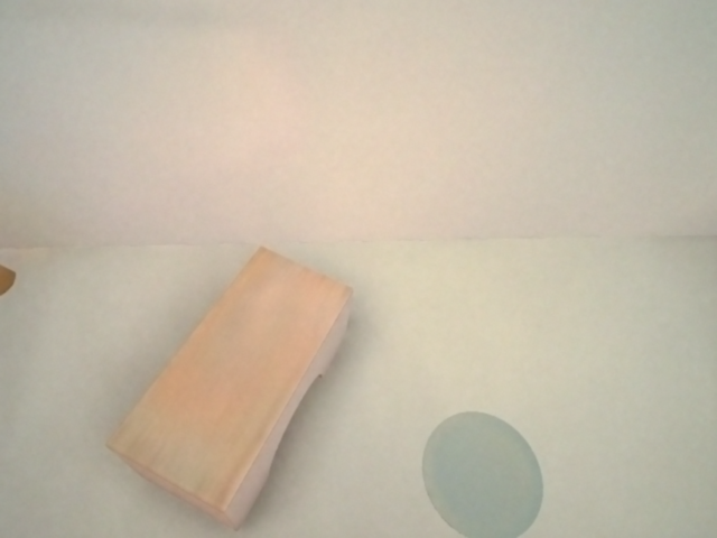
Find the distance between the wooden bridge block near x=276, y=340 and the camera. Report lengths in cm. Looks like 11.3 centimetres.
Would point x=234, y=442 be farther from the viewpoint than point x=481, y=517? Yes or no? No.
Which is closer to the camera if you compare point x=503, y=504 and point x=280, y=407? Point x=280, y=407, it seems.
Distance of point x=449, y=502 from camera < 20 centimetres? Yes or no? Yes.
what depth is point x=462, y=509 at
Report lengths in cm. Roughly 12.4 centimetres.
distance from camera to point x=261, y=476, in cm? 11.3 centimetres or so.
